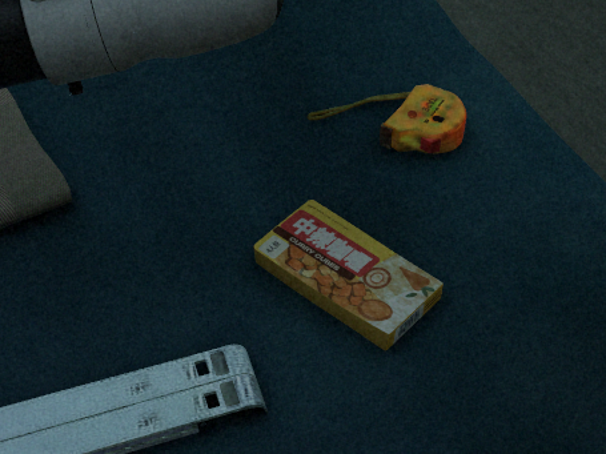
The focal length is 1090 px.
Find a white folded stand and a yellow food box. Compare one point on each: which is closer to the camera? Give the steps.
White folded stand: at (25, 425), depth ≈ 83.4 cm
Yellow food box: at (352, 266), depth ≈ 95.3 cm
Comparison: 83.4 < 95.3
Closer: white folded stand
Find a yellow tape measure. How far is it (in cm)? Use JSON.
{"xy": [440, 131], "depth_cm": 105.9}
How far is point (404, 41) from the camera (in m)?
1.21
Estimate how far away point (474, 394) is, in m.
0.89
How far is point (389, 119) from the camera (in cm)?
106.8
